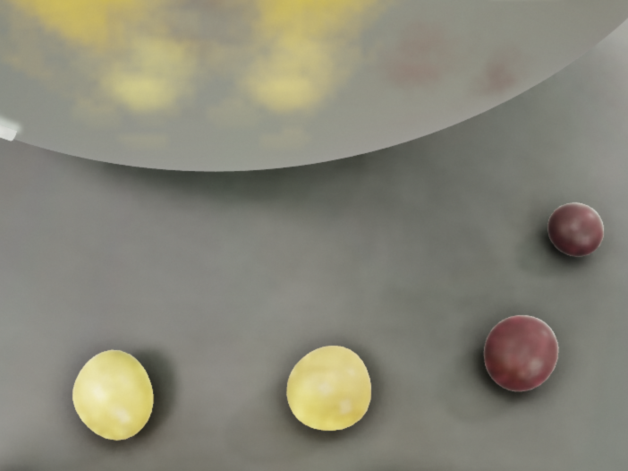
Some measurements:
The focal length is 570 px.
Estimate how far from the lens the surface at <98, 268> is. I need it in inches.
~4.5 inches
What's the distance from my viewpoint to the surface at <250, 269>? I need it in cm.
~11.8 centimeters
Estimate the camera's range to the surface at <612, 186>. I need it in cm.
~15.0 centimeters
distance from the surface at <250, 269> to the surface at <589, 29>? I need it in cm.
~7.9 centimeters
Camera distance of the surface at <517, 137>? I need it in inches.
~6.2 inches
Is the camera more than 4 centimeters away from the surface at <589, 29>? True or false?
true
